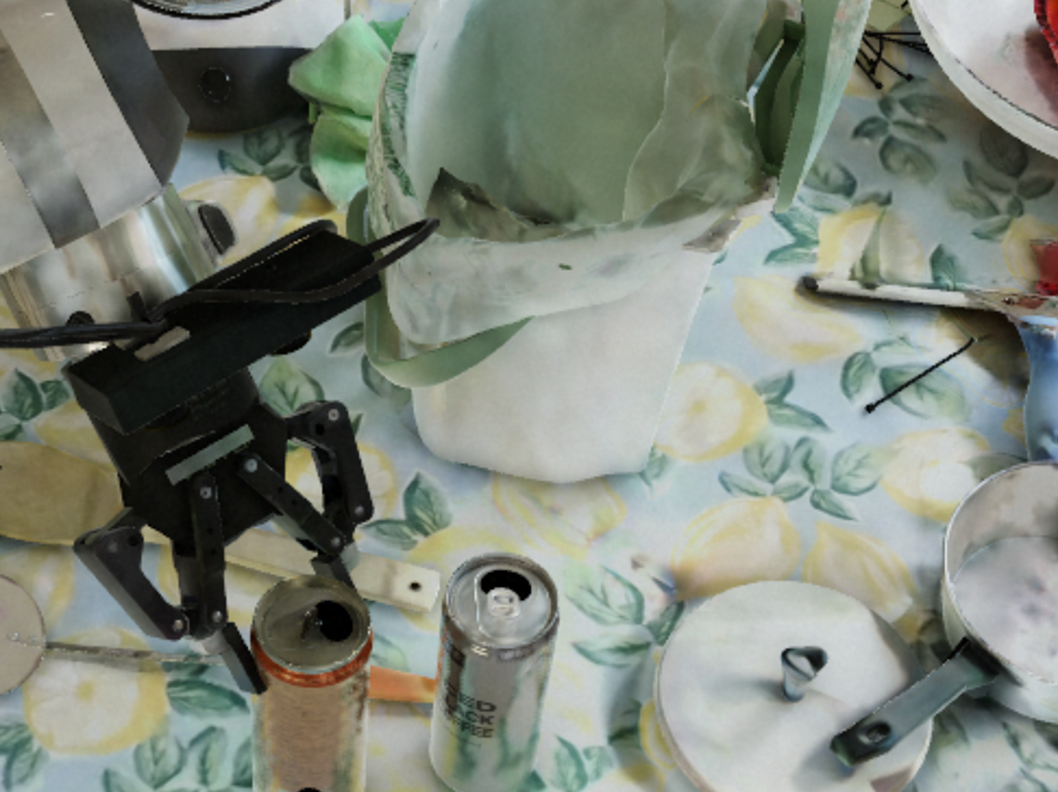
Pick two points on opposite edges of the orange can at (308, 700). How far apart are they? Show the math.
Actual size ~ 5.5 cm
Edge pixels: (250, 700), (367, 700)
Size in pixels = 367 - 250 = 117 px
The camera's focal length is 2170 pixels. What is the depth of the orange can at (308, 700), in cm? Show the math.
Depth = focal length * actual size / size in pixels = 2170 * 5.5 / 117 = 102.0 cm
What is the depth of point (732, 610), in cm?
120.9
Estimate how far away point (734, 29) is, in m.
1.15
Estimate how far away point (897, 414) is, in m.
1.33
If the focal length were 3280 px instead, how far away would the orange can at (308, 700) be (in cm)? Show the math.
Depth = focal length * actual size / size in pixels = 3280 * 5.5 / 117 = 154.2 cm
